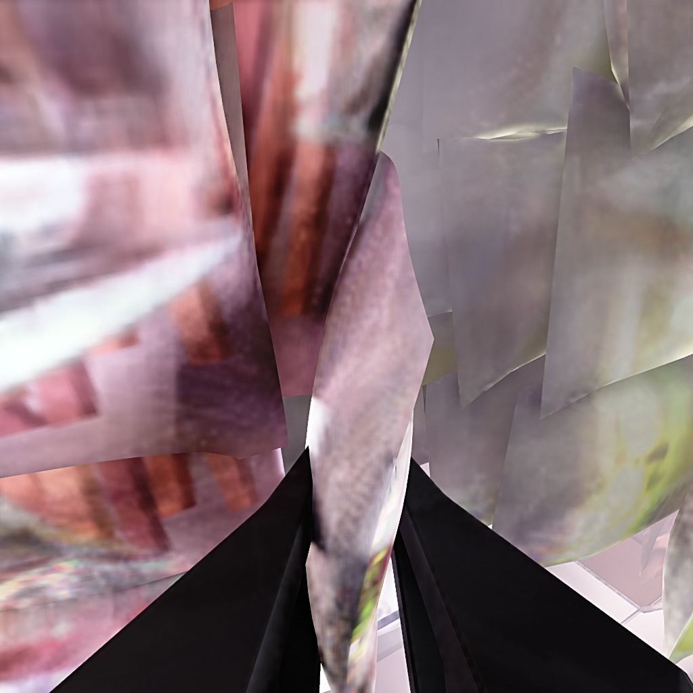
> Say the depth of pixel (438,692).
In this image, the depth of pixel (438,692) is roughly 82 mm.
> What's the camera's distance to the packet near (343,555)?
The range from the camera to the packet near (343,555) is 67 mm.
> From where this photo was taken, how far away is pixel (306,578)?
From the viewpoint of this photo, pixel (306,578) is 95 mm away.
